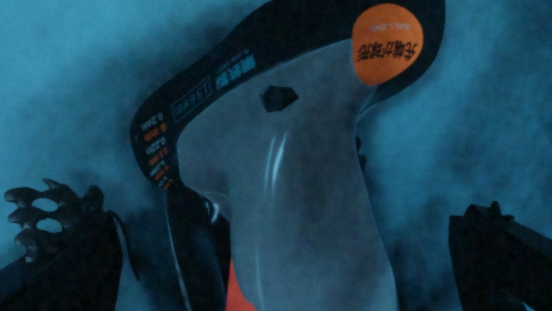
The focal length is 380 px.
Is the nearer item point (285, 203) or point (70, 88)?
point (285, 203)

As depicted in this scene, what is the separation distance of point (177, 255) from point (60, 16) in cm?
5.8

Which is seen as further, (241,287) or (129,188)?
(129,188)

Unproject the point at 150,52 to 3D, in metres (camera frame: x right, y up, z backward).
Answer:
(-0.028, 0.022, -0.083)

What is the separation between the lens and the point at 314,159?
64 mm

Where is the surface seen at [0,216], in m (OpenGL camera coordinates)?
(-0.068, -0.015, -0.091)

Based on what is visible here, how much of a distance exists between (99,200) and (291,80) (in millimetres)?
46

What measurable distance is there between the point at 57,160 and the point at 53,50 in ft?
0.08

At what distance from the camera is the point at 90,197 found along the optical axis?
7.4 cm

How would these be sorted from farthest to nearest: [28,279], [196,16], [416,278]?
[416,278] → [196,16] → [28,279]

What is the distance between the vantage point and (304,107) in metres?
0.06

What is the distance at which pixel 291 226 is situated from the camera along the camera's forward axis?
6.1 centimetres

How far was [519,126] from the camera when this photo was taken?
0.09m

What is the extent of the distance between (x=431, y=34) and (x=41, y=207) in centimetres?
9.5

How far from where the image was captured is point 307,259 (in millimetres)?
62

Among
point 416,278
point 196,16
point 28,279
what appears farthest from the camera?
point 416,278

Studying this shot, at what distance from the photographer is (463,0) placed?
0.275 ft

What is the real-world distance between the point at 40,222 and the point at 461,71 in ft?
0.35

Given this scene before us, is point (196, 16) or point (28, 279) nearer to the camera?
point (28, 279)

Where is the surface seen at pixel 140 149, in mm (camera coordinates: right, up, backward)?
(-30, 1, -82)

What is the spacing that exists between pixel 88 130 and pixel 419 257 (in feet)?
0.29

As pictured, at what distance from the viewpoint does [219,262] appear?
0.07 metres

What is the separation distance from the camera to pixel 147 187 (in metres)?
0.09
